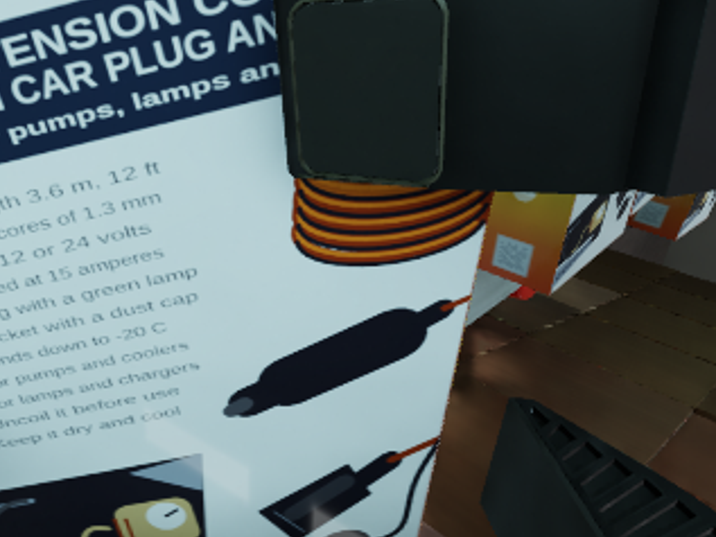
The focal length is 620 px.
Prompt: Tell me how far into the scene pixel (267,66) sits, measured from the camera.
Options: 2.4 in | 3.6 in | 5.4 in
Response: 3.6 in

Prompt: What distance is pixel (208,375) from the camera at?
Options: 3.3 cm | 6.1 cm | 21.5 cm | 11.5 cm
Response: 11.5 cm

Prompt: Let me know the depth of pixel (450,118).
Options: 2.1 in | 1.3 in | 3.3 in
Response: 3.3 in

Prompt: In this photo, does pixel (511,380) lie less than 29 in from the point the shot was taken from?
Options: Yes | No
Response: No

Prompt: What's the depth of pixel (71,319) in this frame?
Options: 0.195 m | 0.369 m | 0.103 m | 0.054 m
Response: 0.103 m

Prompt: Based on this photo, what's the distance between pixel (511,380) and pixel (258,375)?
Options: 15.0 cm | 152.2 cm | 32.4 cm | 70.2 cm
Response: 152.2 cm

